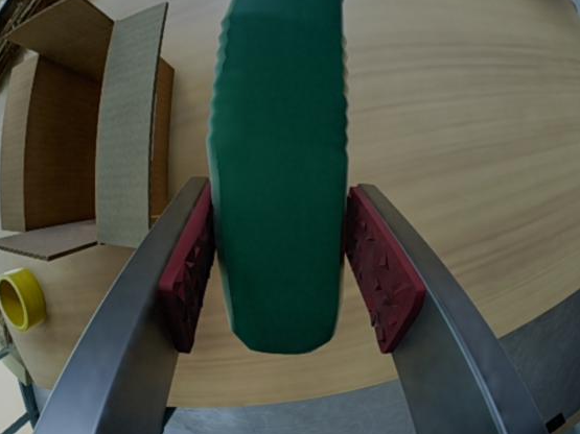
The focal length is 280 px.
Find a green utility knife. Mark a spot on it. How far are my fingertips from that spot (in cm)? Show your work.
Where the fingertips would meet: at (282, 210), depth: about 7.3 cm
Green utility knife: at (297, 107), depth: about 5.2 cm
Forward = object depth - fingertip depth = 5.2 - 7.3 = -2.1 cm
Right of the fingertips: about 0.2 cm
Down from the fingertips: about -2.0 cm
Distance = sqrt(forward^2 + right^2 + down^2) = sqrt((-2.1)^2 + 0.2^2 + (-2.0)^2) = 2.9 cm
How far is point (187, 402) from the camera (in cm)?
29.3
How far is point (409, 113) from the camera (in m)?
0.222
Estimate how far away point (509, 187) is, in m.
0.214
